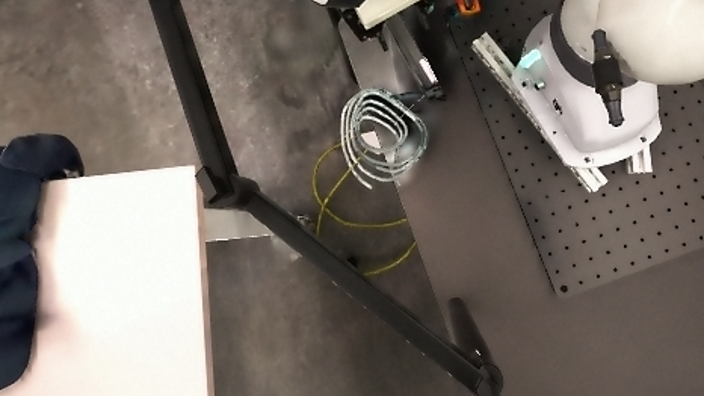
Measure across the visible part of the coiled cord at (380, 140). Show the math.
Actual size ≈ 13.9 cm
Edge pixels: (343, 109), (411, 167)
Size in pixels = √((411 - 343)² + (167 - 109)²) = 89 px
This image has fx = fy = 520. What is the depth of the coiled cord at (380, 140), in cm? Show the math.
Distance from the camera = focal length · actual size / size in pixels = 520 · 13.9 / 89 = 81.2 cm
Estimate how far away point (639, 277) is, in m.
0.73
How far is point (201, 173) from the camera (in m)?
0.35
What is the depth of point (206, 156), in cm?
37.2
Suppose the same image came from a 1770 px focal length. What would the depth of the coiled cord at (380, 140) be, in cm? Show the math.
Distance from the camera = focal length · actual size / size in pixels = 1770 · 13.9 / 89 = 276.4 cm
